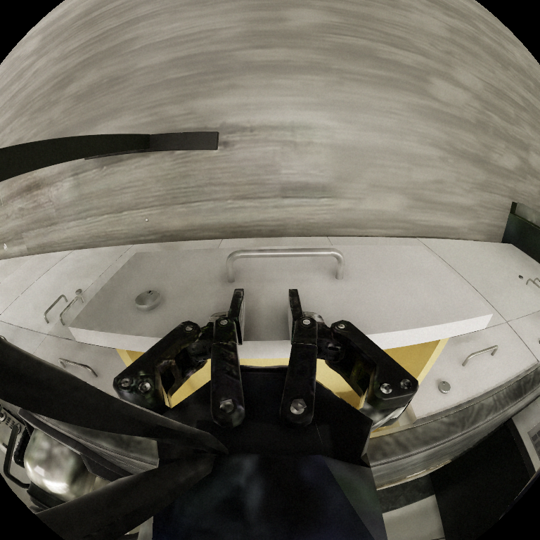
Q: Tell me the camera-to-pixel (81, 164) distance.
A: 77.9 cm
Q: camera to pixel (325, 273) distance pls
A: 22.4 cm
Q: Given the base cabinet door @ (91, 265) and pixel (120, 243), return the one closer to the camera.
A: the base cabinet door @ (91, 265)
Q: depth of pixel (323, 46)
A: 58.3 cm
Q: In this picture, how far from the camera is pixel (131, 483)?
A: 1.4 cm
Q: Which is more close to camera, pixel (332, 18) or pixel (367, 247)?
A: pixel (367, 247)
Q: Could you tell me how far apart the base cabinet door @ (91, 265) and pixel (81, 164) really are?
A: 52.6 cm
